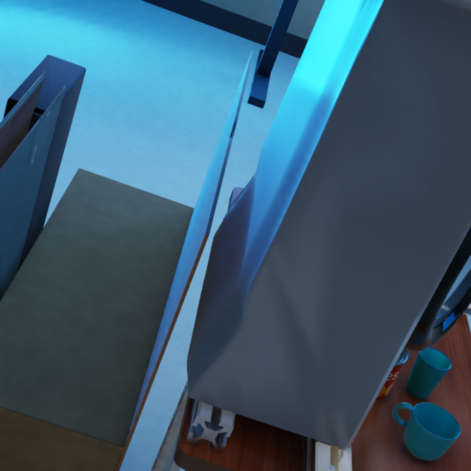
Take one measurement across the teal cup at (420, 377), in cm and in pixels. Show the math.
Real size ≈ 6.2 cm
Edges: (409, 392), (441, 352)
Size in the image = √((441 - 409)² + (392 - 352)²) = 51 px
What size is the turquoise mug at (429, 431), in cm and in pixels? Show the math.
Real size ≈ 6.9 cm
Edges: (400, 402), (447, 450)
Size in the image = √((447 - 400)² + (450 - 402)²) = 67 px
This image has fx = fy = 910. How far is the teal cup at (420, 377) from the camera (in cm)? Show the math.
Distance = focal length · real size / size in the image = 910 · 6.2 / 51 = 110.6 cm
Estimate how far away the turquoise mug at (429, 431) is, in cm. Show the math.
Distance = focal length · real size / size in the image = 910 · 6.9 / 67 = 93.7 cm
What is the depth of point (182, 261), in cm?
128.6
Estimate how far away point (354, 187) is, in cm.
75.8
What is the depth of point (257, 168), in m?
1.056
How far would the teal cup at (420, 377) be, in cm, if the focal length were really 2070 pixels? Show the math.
Distance = focal length · real size / size in the image = 2070 · 6.2 / 51 = 251.6 cm
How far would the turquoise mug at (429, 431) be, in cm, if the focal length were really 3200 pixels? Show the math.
Distance = focal length · real size / size in the image = 3200 · 6.9 / 67 = 329.6 cm
